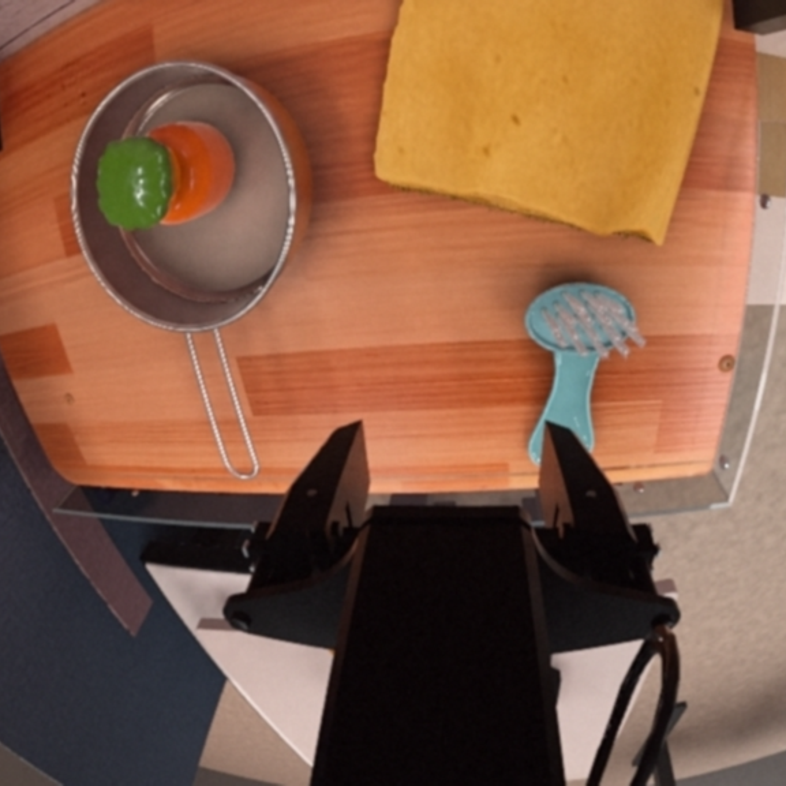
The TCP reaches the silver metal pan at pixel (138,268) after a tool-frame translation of 13.7 cm to the left, 5.3 cm up and 5.5 cm forward.
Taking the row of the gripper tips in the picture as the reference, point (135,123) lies above it.
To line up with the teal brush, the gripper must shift right.
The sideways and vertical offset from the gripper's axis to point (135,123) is 13.2 cm to the left and 11.5 cm up.
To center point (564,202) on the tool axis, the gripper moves 4.0 cm to the right and 7.1 cm up.
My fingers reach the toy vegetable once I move 9.3 cm to the left, 8.8 cm up and 1.2 cm forward.
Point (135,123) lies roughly 18.5 cm from the fingertips.
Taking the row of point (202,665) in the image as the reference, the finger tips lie above it.
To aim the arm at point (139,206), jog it 9.9 cm to the left and 8.2 cm up.
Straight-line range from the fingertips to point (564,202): 9.7 cm.
